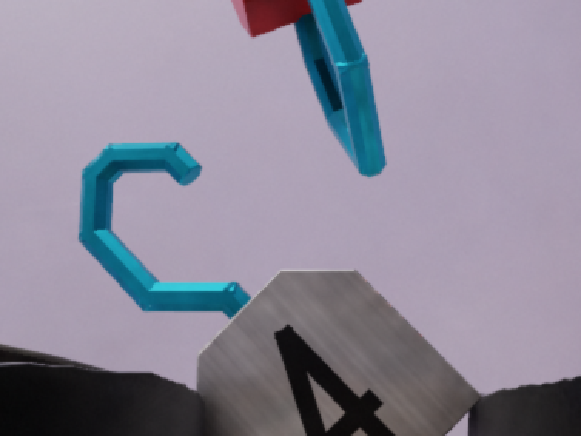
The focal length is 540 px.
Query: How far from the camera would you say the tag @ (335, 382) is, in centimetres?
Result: 7.8
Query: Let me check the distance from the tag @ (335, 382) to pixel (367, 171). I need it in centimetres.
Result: 3.3
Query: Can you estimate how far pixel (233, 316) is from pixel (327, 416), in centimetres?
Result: 2.1
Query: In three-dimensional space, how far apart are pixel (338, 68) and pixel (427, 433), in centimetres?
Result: 5.3
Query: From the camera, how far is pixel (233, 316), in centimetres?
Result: 8.3
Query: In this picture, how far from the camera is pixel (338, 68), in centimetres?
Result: 7.4
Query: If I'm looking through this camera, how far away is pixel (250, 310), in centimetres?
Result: 8.1
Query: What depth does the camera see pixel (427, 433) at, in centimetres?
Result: 7.5
